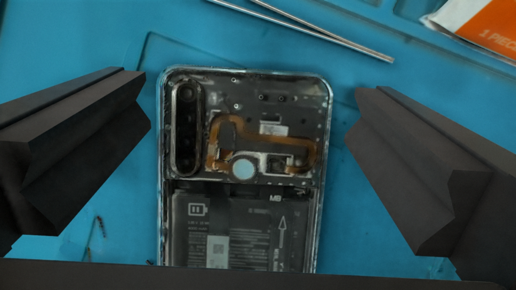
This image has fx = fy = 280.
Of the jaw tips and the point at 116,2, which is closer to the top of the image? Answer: the point at 116,2
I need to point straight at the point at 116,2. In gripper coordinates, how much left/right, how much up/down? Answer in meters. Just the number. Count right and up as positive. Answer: -0.056, 0.035
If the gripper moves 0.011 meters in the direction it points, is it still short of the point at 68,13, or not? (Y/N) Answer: Y
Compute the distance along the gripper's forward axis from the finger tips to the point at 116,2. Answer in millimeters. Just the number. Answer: 24
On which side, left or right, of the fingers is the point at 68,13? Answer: left
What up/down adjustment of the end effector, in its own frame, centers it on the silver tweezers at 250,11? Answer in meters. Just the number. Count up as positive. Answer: 0.031
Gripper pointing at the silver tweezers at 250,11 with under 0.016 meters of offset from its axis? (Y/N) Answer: N
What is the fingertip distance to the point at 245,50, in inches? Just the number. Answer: 1.0
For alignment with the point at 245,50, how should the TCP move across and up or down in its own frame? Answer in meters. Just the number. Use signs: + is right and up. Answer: -0.003, 0.016
